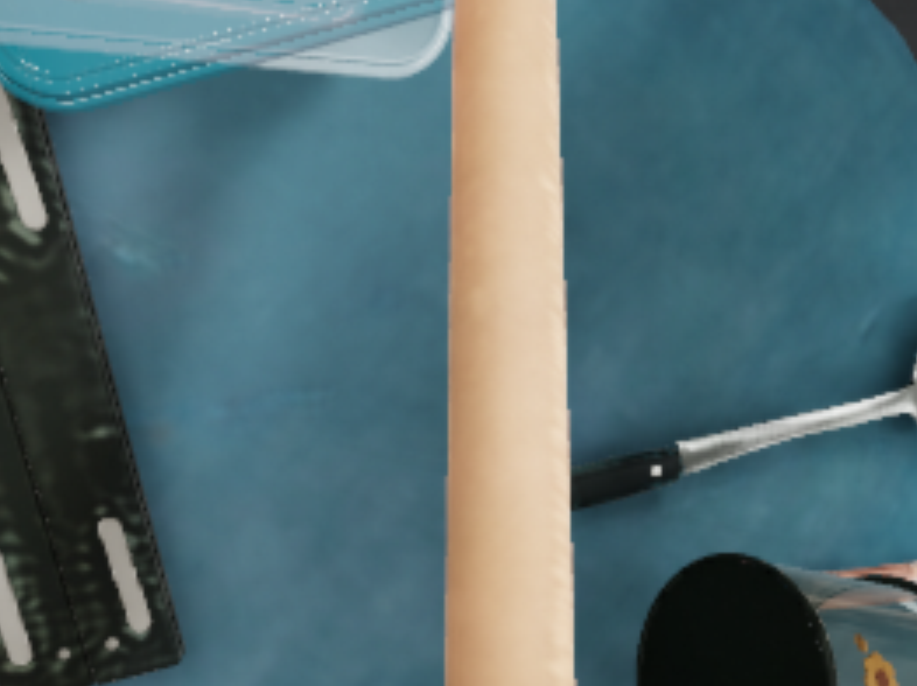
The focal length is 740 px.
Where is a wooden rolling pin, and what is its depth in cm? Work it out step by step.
Location: (505, 232)
Edge pixels: (448, 525), (569, 525)
Size in pixels = 569 - 448 = 121 px
Real size ≈ 2.3 cm
Depth = focal length · real size / size in pixels = 740 · 2.3 / 121 = 14.1 cm
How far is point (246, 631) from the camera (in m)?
0.306
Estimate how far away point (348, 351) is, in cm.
29.4
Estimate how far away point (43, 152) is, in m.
0.239
